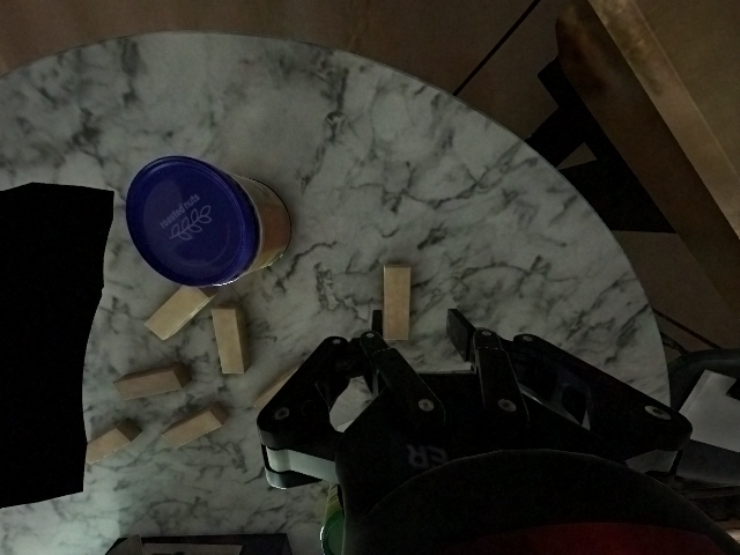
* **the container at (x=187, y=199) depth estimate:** 148 mm
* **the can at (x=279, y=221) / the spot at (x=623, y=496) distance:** 208 mm
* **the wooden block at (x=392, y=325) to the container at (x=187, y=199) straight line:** 190 mm
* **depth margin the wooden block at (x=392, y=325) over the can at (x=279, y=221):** 35 mm
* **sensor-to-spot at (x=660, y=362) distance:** 244 mm
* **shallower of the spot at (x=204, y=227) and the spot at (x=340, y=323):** the spot at (x=204, y=227)
